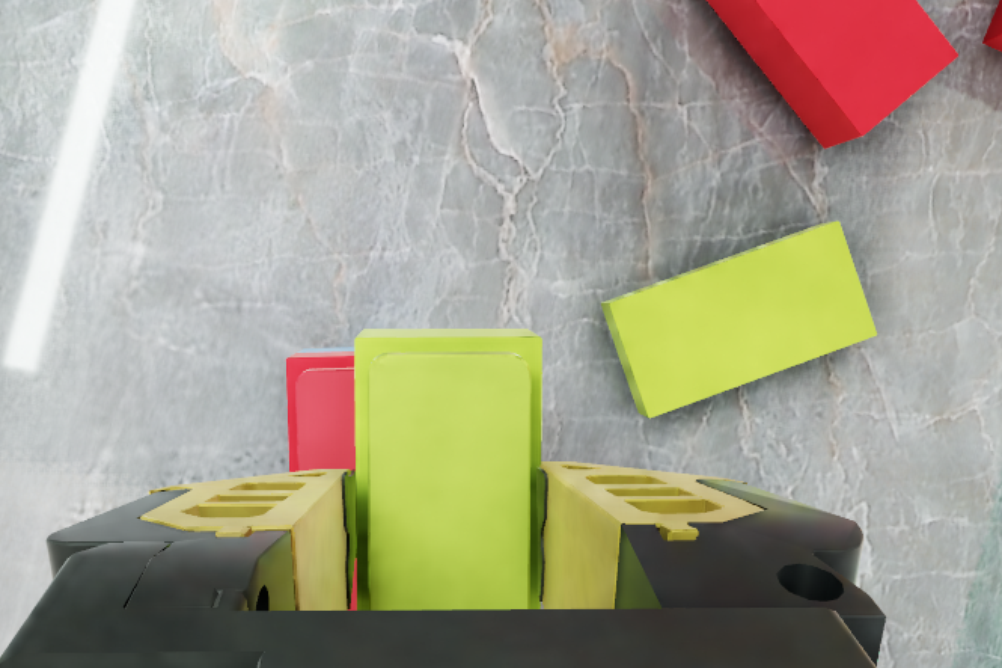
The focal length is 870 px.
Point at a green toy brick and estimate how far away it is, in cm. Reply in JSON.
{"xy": [431, 435], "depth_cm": 14.2}
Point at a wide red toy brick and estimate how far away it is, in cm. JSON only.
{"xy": [841, 11], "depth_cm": 21.4}
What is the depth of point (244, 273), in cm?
23.3
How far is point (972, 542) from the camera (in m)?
0.244
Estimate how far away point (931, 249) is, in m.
0.241
